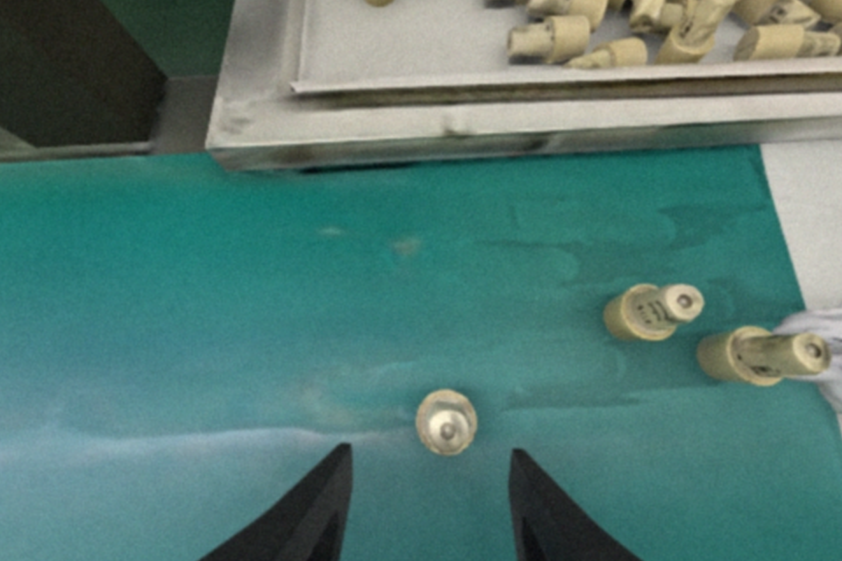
### How far into the scene is the component at x=620, y=316, counting from the camera?
146 millimeters

